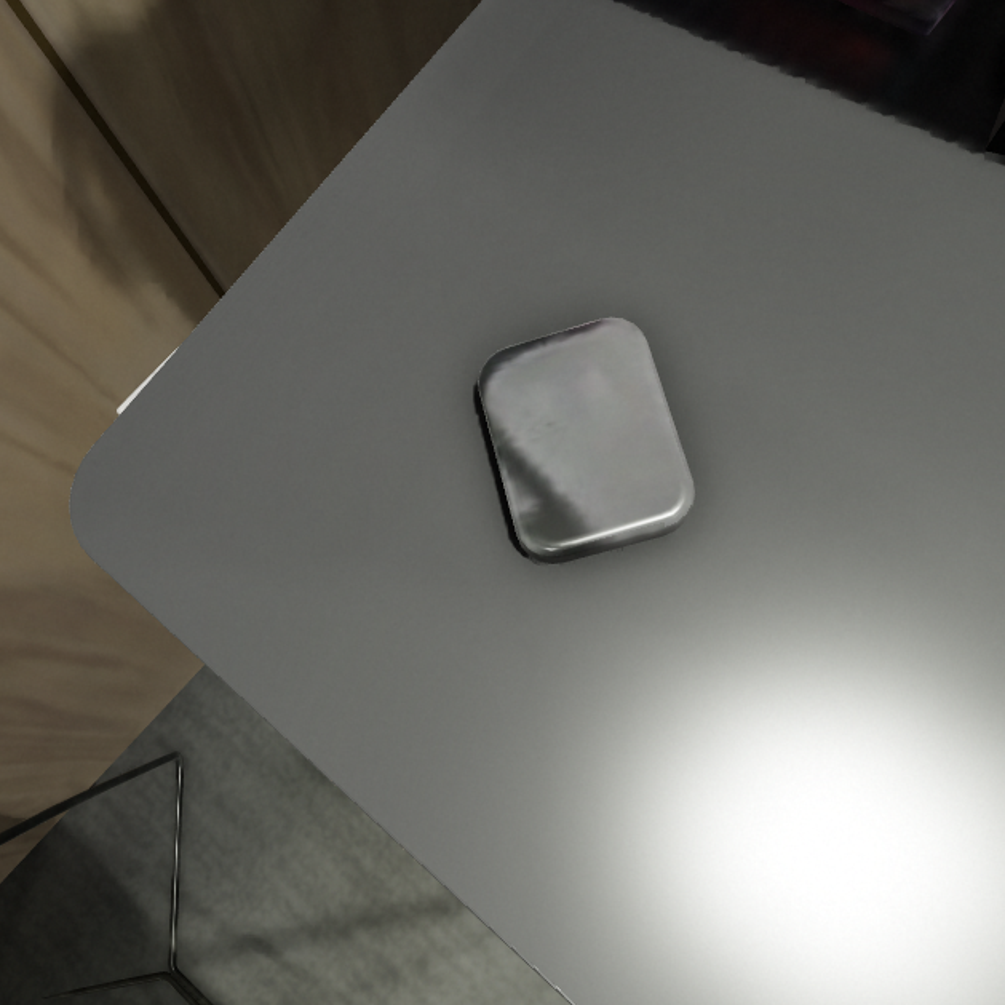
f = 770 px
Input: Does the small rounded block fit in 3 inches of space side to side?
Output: Yes.
